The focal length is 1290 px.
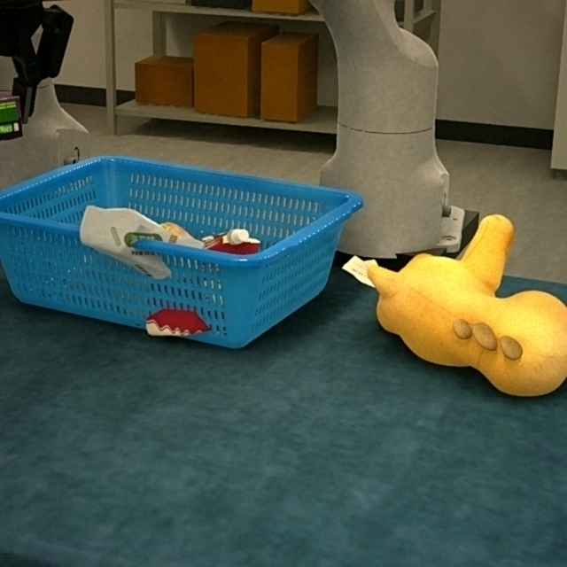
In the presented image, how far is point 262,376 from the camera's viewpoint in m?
1.19

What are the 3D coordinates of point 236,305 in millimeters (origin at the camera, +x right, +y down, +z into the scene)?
(-45, 20, 1218)

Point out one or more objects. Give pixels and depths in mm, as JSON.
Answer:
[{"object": "plush dinosaur", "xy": [469, 320], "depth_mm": 1166}, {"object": "blue basket", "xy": [263, 300], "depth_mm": 1246}, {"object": "red pouch", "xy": [169, 321], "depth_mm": 1254}, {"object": "white snack bag", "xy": [124, 232], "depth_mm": 1208}]

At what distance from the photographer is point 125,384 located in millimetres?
1169

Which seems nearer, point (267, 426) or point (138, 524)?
point (138, 524)

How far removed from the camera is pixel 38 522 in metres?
0.94

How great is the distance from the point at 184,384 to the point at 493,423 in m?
0.28

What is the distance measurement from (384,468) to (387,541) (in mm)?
111

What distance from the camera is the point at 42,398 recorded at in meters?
1.14

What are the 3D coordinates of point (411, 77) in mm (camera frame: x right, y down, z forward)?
(139, -224, 1405)

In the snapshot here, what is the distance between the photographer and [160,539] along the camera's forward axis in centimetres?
92.2

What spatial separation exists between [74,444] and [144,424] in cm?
6.6

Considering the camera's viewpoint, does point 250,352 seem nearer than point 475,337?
No

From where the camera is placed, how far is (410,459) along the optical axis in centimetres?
104.5

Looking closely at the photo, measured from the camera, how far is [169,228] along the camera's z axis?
1.33 m

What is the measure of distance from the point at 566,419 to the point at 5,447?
1.562 ft

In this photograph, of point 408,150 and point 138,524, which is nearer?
point 138,524

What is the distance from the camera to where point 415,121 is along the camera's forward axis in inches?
56.12
